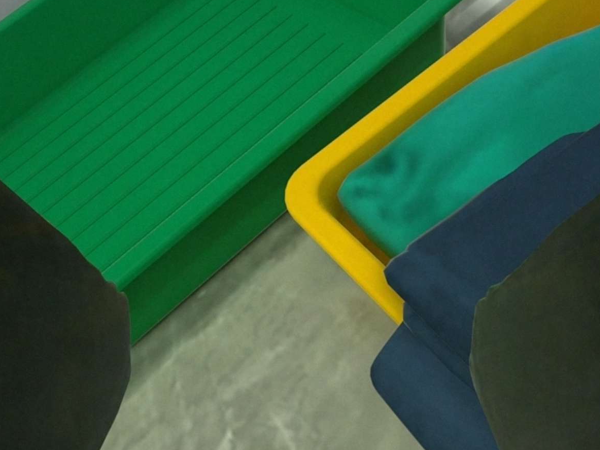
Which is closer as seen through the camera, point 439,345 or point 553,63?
point 439,345

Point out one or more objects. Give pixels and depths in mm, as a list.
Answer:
- teal cloth (516,115): 264 mm

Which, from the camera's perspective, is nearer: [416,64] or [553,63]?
[553,63]

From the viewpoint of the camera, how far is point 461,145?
0.265 metres

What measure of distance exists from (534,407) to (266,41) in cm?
40.1

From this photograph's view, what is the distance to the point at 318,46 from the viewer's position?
0.422m

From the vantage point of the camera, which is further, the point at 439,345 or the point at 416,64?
the point at 416,64

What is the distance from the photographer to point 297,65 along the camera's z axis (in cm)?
41.7

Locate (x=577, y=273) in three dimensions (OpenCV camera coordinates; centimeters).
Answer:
(2.6, 0.5, 6.0)

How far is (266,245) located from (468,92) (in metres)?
0.132

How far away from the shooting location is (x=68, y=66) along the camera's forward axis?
18.43 inches

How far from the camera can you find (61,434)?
69mm

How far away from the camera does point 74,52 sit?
0.466 m

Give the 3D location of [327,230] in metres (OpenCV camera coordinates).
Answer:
(0.011, 0.002, 0.262)

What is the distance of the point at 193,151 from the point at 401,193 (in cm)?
17.7

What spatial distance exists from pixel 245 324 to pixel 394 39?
15.8 cm

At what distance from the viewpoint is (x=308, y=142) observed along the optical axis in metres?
0.328

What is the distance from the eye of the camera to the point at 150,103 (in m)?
0.438
